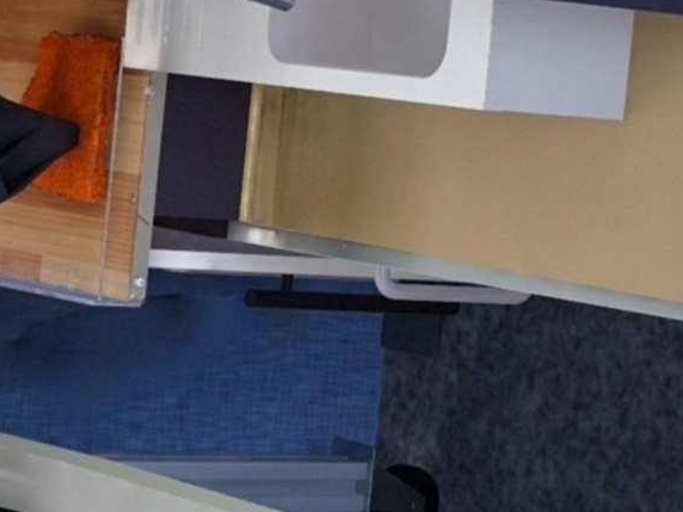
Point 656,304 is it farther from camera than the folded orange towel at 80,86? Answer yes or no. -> no
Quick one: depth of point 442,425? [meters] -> 2.66 m
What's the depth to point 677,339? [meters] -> 2.44 m
